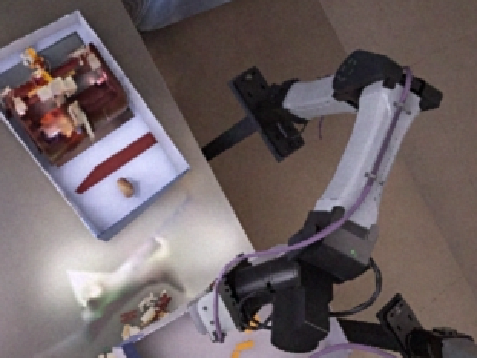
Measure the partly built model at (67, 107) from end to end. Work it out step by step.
True size ≈ 20.6 cm
Endpoints: (26, 48), (93, 145)
Size in pixels = sqrt((93 - 26)^2 + (145 - 48)^2) = 118 px
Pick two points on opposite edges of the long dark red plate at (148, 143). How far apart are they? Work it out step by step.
True size ≈ 18.7 cm
Endpoints: (75, 189), (153, 136)
Size in pixels = sqrt((153 - 75)^2 + (189 - 136)^2) = 94 px
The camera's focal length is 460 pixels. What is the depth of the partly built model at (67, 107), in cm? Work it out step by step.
Distance = focal length * true size / size in pixels = 460 * 20.6 / 118 = 80.3 cm
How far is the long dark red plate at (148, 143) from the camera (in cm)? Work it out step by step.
Distance = focal length * true size / size in pixels = 460 * 18.7 / 94 = 91.5 cm
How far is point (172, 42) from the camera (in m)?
1.522
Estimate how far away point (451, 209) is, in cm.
180.8
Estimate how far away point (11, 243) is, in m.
0.816
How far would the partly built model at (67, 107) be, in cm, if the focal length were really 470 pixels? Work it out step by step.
Distance = focal length * true size / size in pixels = 470 * 20.6 / 118 = 82.1 cm
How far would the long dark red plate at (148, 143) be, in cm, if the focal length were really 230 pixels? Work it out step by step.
Distance = focal length * true size / size in pixels = 230 * 18.7 / 94 = 45.8 cm
